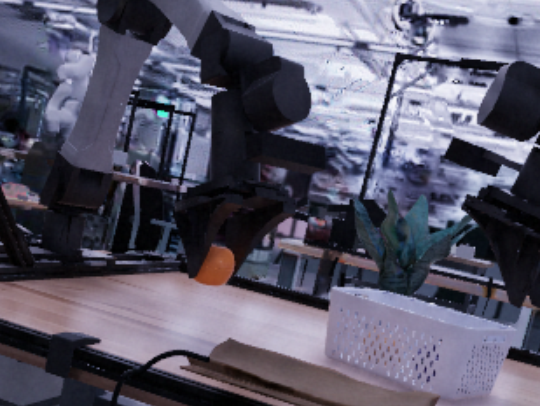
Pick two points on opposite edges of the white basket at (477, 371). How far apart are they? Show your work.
Physical size ≈ 20.5 cm
Edges: (328, 320), (499, 369)
Apparent size = √((499 - 328)² + (369 - 320)²) = 178 px
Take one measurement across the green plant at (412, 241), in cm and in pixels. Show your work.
Physical size ≈ 15.4 cm
Edges: (363, 246), (463, 237)
Apparent size = √((463 - 363)² + (246 - 237)²) = 100 px
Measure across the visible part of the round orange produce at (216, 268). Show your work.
Physical size ≈ 4.6 cm
Edges: (208, 285), (227, 248)
Apparent size = √((227 - 208)² + (285 - 248)²) = 42 px
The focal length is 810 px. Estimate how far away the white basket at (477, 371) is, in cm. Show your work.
Depth = focal length × physical size / apparent size = 810 × 20.5 / 178 = 93.3 cm
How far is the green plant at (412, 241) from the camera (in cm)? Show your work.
Depth = focal length × physical size / apparent size = 810 × 15.4 / 100 = 124.7 cm
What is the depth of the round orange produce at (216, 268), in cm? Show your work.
Depth = focal length × physical size / apparent size = 810 × 4.6 / 42 = 88.7 cm
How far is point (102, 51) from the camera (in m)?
1.120
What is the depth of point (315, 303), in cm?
145.5
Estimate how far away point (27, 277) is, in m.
1.098
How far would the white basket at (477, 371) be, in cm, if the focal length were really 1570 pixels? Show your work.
Depth = focal length × physical size / apparent size = 1570 × 20.5 / 178 = 180.8 cm
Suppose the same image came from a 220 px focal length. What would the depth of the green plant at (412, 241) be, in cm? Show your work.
Depth = focal length × physical size / apparent size = 220 × 15.4 / 100 = 33.9 cm
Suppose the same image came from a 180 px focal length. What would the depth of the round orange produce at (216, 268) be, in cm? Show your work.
Depth = focal length × physical size / apparent size = 180 × 4.6 / 42 = 19.7 cm
